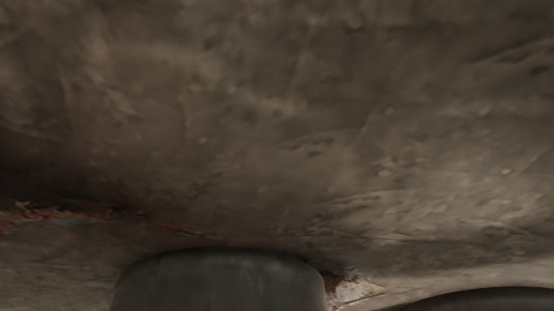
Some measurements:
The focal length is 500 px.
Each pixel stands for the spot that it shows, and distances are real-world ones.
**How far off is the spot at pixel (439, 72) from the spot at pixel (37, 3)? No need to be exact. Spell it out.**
Twenty-two centimetres

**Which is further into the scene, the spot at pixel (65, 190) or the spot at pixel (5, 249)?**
The spot at pixel (5, 249)

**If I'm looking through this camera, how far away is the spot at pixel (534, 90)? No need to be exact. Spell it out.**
Thirty-two centimetres

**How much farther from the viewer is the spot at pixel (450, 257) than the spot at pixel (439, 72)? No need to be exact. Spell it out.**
Twenty-two centimetres

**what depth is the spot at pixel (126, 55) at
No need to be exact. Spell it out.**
Twenty-seven centimetres

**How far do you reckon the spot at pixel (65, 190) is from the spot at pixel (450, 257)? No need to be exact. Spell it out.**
Thirty-seven centimetres

